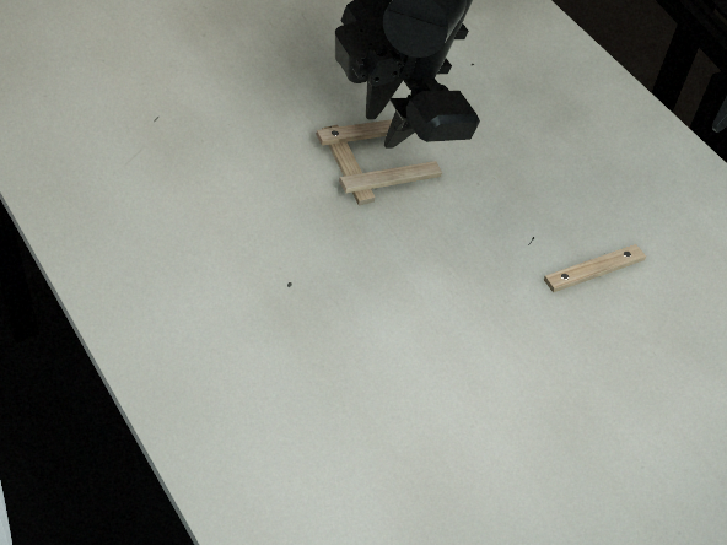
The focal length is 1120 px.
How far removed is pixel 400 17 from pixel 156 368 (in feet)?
1.224

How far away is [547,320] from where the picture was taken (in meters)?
1.068

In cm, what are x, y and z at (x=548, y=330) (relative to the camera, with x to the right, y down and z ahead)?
(17.5, 5.5, 106.1)

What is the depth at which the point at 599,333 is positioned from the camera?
3.493 feet

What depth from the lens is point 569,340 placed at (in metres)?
1.056

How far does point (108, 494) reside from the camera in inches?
68.14

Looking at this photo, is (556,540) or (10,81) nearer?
(556,540)

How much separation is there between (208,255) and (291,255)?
81 mm

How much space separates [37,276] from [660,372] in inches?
49.81

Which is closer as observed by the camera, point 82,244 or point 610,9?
point 82,244

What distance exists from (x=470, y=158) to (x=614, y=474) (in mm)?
384

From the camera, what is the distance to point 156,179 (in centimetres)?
113.6

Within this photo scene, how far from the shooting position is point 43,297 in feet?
6.394

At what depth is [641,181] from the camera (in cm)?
119.6

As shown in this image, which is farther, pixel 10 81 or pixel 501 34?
pixel 501 34

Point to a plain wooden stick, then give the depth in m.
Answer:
[412,171], 1.161 m

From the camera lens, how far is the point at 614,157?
1214 millimetres

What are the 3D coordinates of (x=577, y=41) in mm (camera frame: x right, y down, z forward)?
(254, -275, 1332)
